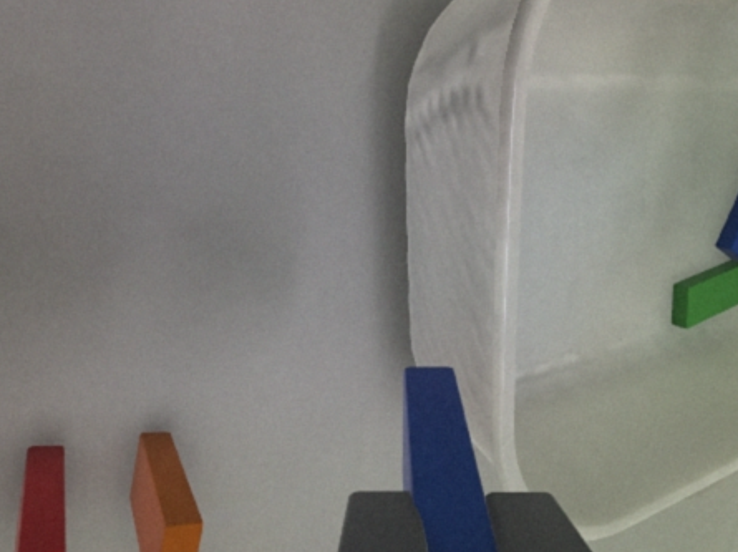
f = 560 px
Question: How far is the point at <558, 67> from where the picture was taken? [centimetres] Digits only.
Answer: 18.4

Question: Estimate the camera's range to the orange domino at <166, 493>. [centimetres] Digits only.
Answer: 12.4

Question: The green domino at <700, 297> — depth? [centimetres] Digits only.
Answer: 23.7

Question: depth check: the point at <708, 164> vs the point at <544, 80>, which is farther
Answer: point at <708, 164>

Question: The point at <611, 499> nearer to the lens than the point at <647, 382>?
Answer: Yes

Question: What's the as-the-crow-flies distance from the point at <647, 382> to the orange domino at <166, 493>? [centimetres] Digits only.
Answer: 18.2

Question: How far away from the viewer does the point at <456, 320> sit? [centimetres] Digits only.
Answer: 14.1

